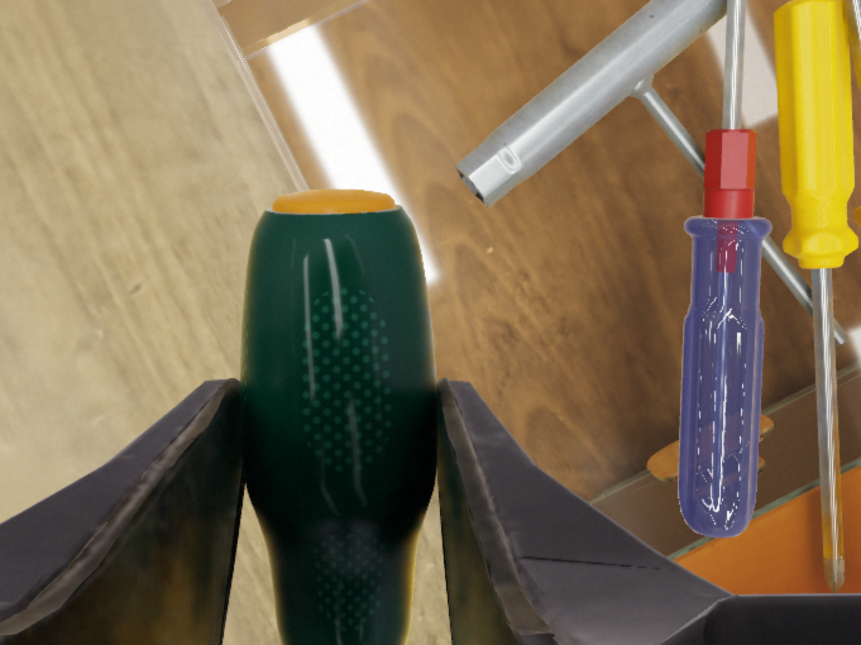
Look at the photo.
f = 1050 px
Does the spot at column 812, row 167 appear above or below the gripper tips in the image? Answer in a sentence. In the image, the spot at column 812, row 167 is above the gripper tips.
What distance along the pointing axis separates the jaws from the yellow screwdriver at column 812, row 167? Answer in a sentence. Counting only the direction the gripper points, the yellow screwdriver at column 812, row 167 is ahead of the jaw tips by 10.9 centimeters.
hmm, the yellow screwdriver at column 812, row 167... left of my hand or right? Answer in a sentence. To reach the yellow screwdriver at column 812, row 167, the hand has to go right.
